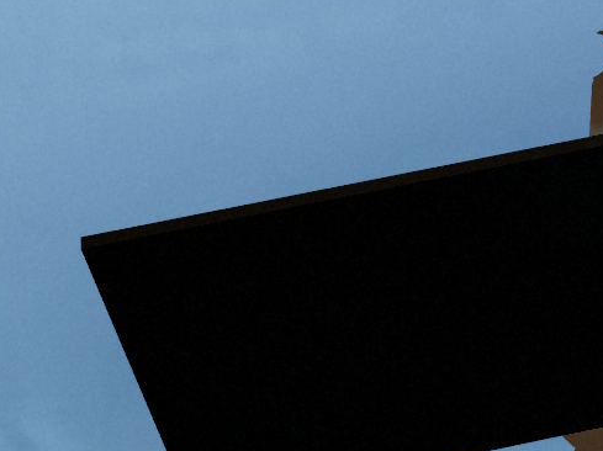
[request] depth from camera for the surface at (507, 213)
Report lengths in inches. Use a full sentence.
[reply] In this image, the depth of the surface at (507, 213) is roughly 5.8 inches.
[request] Depth to the surface at (535, 169), please. Report lengths in inches. Use a full sentence.
[reply] Relative to the camera, the surface at (535, 169) sits at a depth of 5.5 inches.
[request] Say the depth of the surface at (206, 388). Report lengths in inches. Tell me briefly.
[reply] The depth at the surface at (206, 388) is 6.5 inches.
[request] the depth at the surface at (543, 280) (inches)? Use a full sentence.
[reply] The surface at (543, 280) lies at roughly 6.2 inches from the camera.
[request] For this image, determine the depth of the surface at (215, 423). Report lengths in inches. Use a full sentence.
[reply] The camera is separated from the surface at (215, 423) by 6.8 inches.
[request] Depth of the surface at (347, 329) from the viewer (inches)? Use a full sentence.
[reply] The surface at (347, 329) lies at roughly 6.3 inches from the camera.
[request] how about the surface at (419, 408), is it farther than 17 inches from the camera
[reply] No
